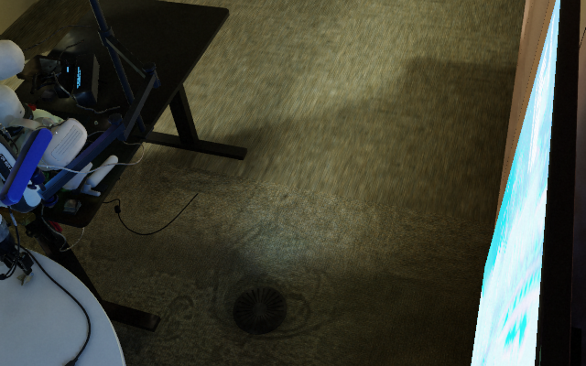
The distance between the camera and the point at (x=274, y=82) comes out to 3.45 meters.
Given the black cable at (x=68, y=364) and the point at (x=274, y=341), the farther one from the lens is the point at (x=274, y=341).
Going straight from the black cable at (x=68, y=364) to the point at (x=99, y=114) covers 0.90 meters.
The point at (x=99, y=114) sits 2.14 meters from the camera.
